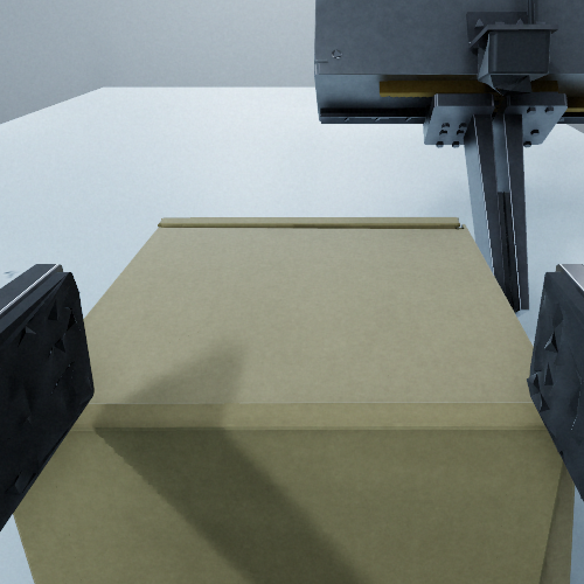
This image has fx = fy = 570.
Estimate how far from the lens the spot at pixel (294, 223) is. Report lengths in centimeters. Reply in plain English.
I'd say 18.6 cm.

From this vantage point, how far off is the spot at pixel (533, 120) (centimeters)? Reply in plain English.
About 24.8 cm from the camera.

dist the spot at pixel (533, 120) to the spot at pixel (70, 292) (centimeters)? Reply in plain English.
I'd say 22.8 cm.

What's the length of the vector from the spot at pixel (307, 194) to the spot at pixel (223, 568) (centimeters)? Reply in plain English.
Straight line: 38.5 cm.

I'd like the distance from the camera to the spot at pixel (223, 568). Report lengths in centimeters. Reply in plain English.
About 11.7 cm.

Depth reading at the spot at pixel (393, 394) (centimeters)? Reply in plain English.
10.8 cm.

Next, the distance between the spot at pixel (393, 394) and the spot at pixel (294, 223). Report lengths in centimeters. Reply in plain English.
9.0 cm

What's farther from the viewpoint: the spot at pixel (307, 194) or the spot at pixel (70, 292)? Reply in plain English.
The spot at pixel (307, 194) sits farther back.

